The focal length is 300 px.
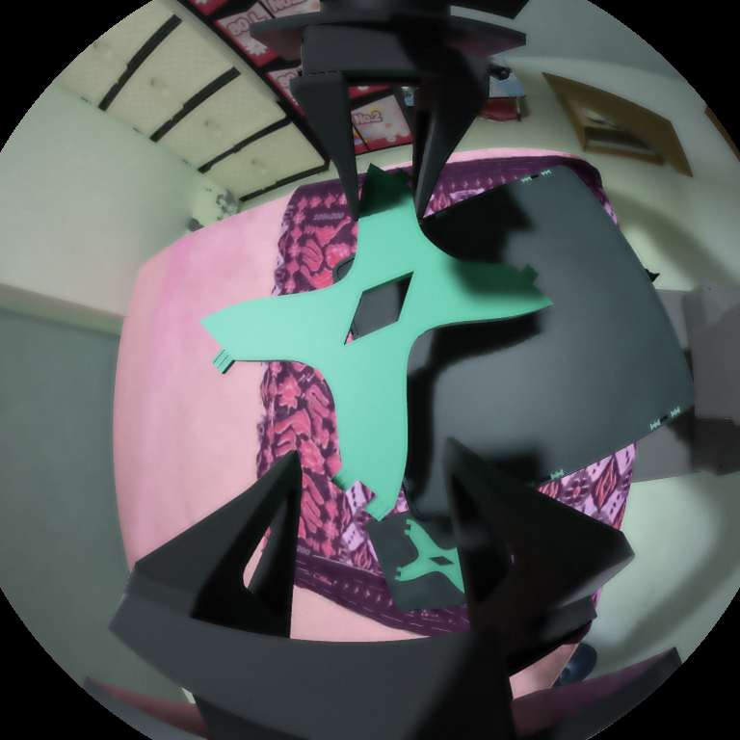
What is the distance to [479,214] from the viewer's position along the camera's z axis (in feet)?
0.615

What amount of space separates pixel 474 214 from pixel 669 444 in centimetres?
79.5

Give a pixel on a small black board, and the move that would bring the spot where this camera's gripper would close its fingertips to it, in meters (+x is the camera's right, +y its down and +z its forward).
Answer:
(410, 599), offset (0.073, 0.379, 0.305)

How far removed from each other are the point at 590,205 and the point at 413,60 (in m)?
0.174

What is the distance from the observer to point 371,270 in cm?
13.1

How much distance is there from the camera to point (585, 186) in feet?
0.509

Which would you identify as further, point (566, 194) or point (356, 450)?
point (566, 194)

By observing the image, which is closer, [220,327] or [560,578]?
[560,578]

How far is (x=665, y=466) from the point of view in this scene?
0.455 metres

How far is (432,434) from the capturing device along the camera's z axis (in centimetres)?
18.5

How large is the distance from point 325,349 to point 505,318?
0.284 ft

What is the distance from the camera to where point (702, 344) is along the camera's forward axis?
284mm

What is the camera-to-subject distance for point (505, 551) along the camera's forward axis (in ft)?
1.225

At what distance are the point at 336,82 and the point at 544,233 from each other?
0.167m

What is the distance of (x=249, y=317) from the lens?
12.8 centimetres

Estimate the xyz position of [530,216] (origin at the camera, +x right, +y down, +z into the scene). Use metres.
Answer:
(0.116, -0.111, 0.172)

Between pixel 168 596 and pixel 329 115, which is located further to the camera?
pixel 329 115

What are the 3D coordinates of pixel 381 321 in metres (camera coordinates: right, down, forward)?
(0.008, -0.035, 0.208)
